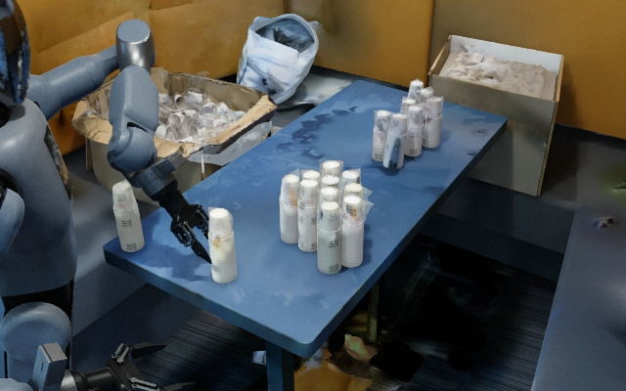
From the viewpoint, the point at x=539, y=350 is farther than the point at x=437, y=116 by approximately 0.54m.
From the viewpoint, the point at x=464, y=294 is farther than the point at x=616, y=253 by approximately 0.73m.
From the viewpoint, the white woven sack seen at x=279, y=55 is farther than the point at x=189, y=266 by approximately 1.11m.
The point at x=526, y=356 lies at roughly 2.52m from the camera.
